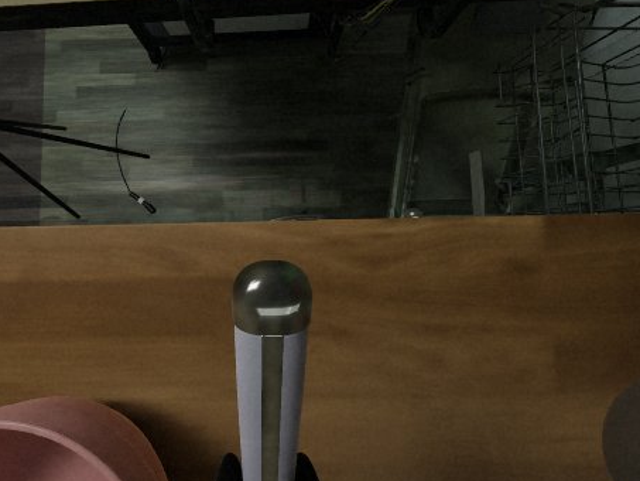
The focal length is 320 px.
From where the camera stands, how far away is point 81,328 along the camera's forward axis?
247 millimetres

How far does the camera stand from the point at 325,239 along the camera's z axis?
0.904 feet

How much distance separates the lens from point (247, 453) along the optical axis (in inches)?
2.72

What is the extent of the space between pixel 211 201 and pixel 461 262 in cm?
99.0

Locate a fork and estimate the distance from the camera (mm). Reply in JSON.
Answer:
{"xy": [267, 396], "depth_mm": 60}

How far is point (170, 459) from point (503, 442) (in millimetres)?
272

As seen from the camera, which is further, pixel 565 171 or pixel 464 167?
pixel 464 167

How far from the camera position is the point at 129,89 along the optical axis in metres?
1.043

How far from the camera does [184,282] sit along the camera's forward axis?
10.18 inches

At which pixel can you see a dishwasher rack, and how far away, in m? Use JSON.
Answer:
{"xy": [592, 174], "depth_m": 0.608}

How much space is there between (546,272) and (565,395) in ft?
0.325

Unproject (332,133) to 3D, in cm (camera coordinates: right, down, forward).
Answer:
(3.5, -40.9, 117.4)

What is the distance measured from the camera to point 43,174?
3.310ft

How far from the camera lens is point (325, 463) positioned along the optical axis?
28.4cm

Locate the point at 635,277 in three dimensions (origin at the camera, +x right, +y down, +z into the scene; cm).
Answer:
(25.3, 2.6, 31.7)

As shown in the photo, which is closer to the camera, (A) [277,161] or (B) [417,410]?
(B) [417,410]

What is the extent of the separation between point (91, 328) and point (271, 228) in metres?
0.176

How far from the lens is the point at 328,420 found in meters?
0.283

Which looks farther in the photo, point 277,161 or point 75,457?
point 277,161
